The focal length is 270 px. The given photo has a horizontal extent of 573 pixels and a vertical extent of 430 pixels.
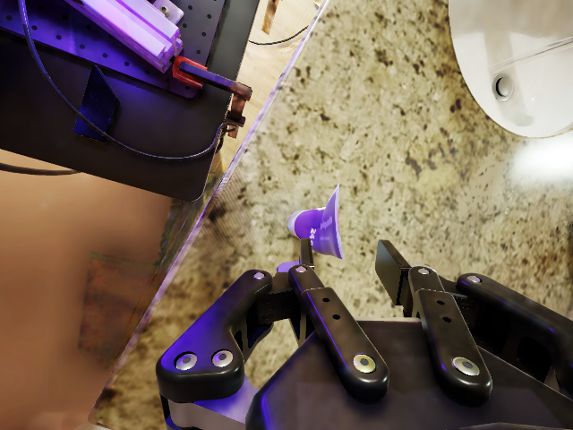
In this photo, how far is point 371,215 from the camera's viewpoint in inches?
12.86

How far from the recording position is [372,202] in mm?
326

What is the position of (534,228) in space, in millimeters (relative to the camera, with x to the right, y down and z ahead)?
(363, 20, 394)

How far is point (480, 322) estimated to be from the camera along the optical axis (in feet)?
0.396

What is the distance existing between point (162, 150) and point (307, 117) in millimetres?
206

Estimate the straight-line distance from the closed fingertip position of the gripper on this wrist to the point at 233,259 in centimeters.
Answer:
15.3

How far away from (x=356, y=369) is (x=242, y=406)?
0.104 ft

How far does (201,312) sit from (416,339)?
24.7 cm

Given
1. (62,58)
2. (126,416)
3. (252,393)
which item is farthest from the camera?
(62,58)

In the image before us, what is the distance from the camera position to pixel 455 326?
8.1 centimetres

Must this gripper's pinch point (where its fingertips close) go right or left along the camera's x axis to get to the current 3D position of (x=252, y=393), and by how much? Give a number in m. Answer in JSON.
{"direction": "left", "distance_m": 0.045}

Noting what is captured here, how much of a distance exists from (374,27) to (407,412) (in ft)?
1.218

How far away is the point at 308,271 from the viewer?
0.393ft

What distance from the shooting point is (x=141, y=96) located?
0.359 m

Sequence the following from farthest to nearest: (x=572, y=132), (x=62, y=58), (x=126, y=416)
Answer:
(x=572, y=132), (x=62, y=58), (x=126, y=416)

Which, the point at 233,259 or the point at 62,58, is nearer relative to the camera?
the point at 233,259

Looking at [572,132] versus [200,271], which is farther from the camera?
[572,132]

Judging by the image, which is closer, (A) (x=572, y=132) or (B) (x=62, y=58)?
(B) (x=62, y=58)

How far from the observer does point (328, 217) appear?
8.26 inches

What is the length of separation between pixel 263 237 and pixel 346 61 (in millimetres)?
221

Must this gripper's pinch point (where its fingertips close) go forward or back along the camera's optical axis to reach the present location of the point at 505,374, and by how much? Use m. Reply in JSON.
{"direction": "back", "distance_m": 0.097}

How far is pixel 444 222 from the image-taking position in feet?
1.160

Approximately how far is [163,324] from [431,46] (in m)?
0.446

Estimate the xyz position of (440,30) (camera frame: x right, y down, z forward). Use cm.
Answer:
(19.1, -23.0, 33.5)

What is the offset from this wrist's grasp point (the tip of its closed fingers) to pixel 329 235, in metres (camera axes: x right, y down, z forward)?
(-0.002, -0.007, 0.041)

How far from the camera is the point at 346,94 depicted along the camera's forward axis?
0.309 meters

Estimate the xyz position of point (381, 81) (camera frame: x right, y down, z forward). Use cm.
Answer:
(11.3, -15.9, 31.9)
